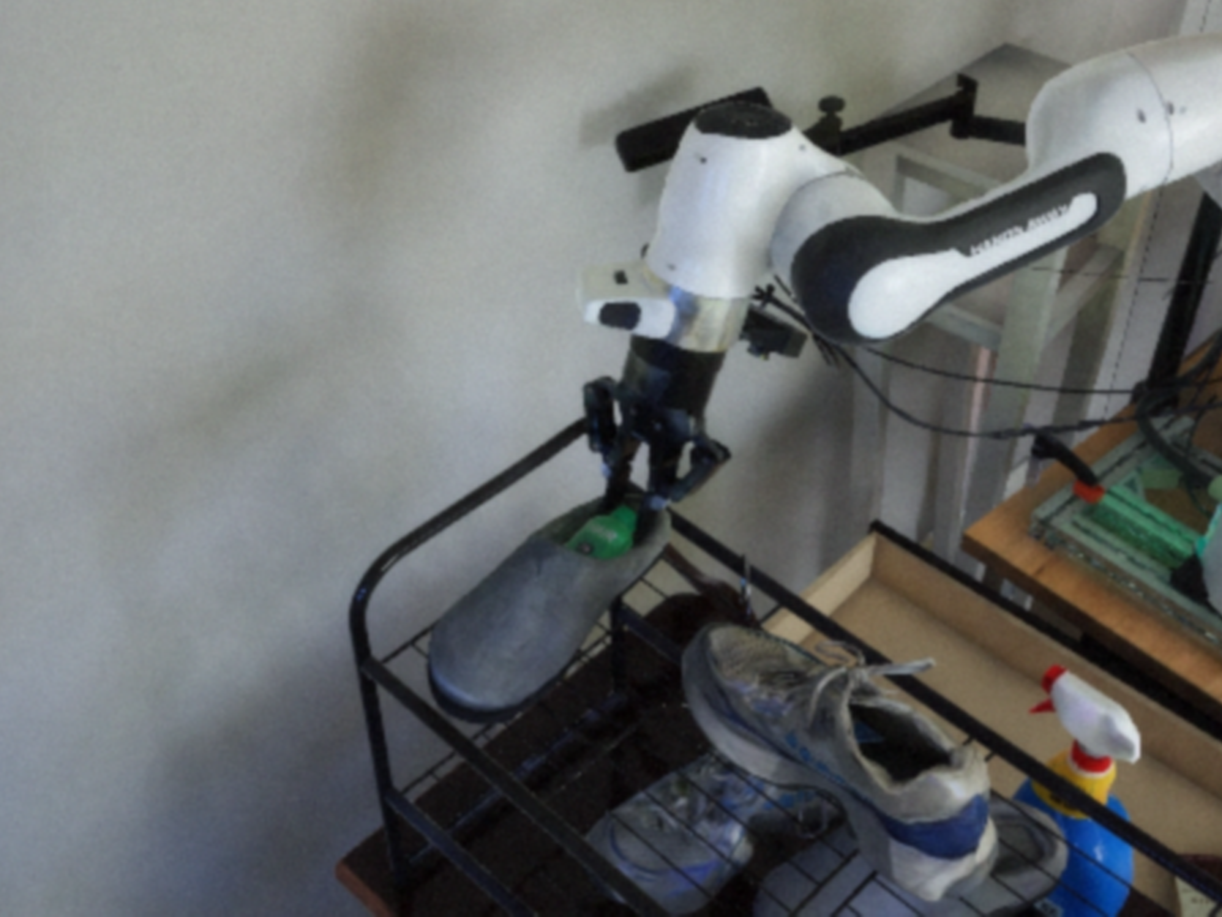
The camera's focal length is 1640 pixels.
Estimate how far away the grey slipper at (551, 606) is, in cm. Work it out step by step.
Real size ≈ 9.0 cm
Opposite edges: (507, 556), (583, 642)
Size in the image = √((583 - 507)² + (642 - 556)²) = 115 px
Distance from the camera = focal length × real size / size in the image = 1640 × 9.0 / 115 = 128.3 cm
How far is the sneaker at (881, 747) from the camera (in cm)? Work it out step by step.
Real size ≈ 25.8 cm
Opposite edges: (713, 622), (998, 835)
Size in the image = √((998 - 713)² + (835 - 622)²) = 356 px
Distance from the camera = focal length × real size / size in the image = 1640 × 25.8 / 356 = 118.9 cm
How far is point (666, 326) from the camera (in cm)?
123.4
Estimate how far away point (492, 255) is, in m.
1.666
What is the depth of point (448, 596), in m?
1.898
